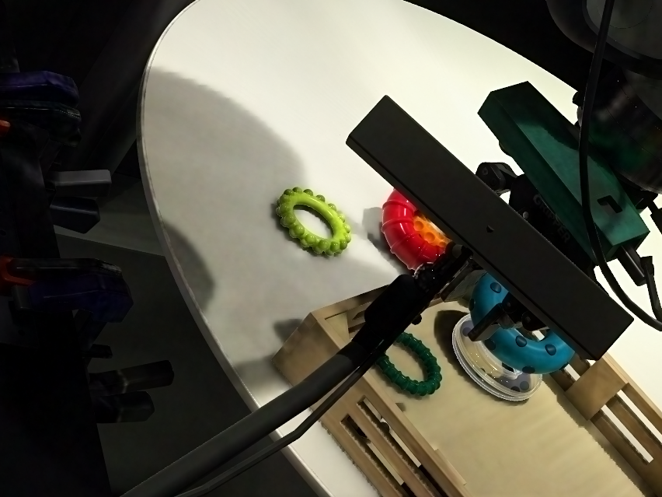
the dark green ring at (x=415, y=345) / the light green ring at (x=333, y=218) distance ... 0.13 m
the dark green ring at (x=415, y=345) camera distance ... 1.19 m
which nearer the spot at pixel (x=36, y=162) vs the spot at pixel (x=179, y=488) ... the spot at pixel (x=179, y=488)
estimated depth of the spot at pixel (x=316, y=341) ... 1.06 m
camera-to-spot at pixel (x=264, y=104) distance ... 1.34 m
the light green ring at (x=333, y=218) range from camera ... 1.25 m
